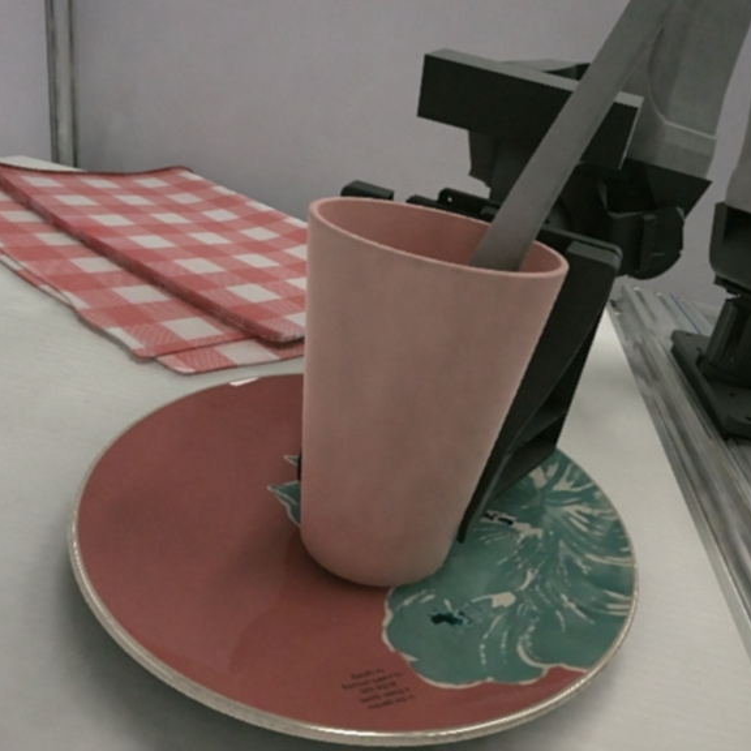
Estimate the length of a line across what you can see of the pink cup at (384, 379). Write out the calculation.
Physical span ≈ 14.2 cm
Edge pixels: (316, 560), (447, 212)
Span in pixels = √((447 − 316)² + (560 − 212)²) = 372 px
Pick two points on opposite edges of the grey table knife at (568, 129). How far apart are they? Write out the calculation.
Physical span ≈ 1.3 cm
Edge pixels: (554, 121), (589, 142)
Span in pixels = √((589 − 554)² + (142 − 121)²) = 41 px
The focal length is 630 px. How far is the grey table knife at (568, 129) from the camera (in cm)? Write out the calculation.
Distance from the camera = focal length × physical span ÷ span in pixels = 630 × 1.3 ÷ 41 = 20.0 cm
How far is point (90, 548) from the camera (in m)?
0.203
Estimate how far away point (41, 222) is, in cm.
53.4
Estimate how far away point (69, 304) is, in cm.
40.6
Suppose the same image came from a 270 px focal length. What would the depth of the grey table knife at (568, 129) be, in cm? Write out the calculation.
Distance from the camera = focal length × physical span ÷ span in pixels = 270 × 1.3 ÷ 41 = 8.6 cm
